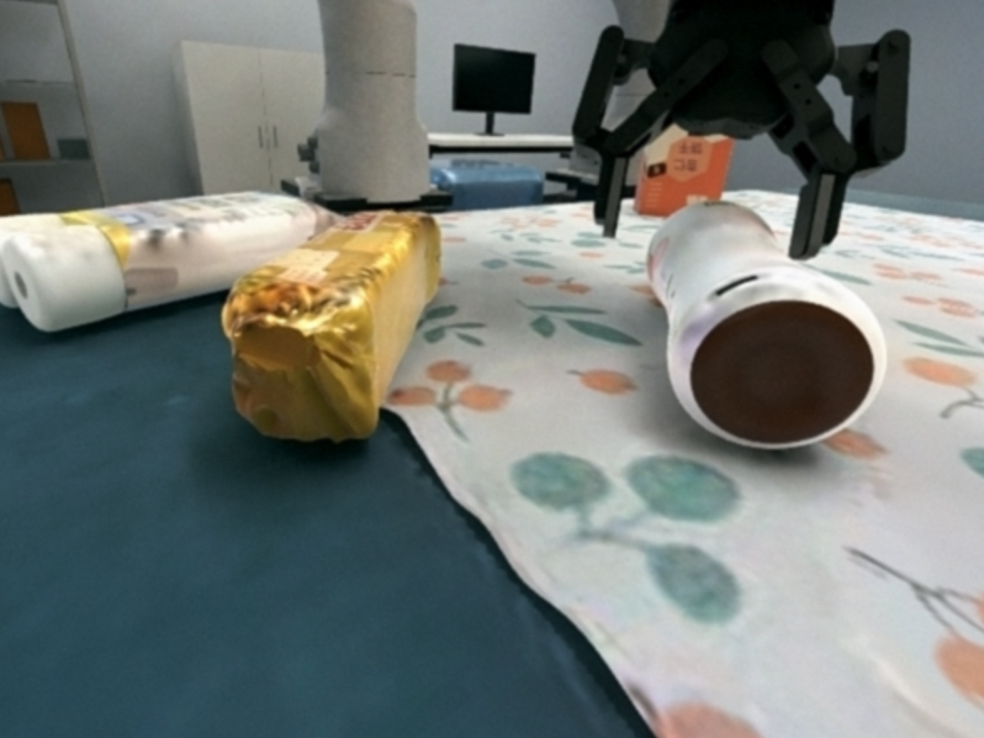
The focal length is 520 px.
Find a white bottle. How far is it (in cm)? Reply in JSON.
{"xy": [727, 276], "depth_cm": 18.4}
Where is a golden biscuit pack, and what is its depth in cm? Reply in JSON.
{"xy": [335, 326], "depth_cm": 15.2}
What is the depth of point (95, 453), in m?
0.178
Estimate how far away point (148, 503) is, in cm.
15.6
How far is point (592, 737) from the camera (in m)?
0.102
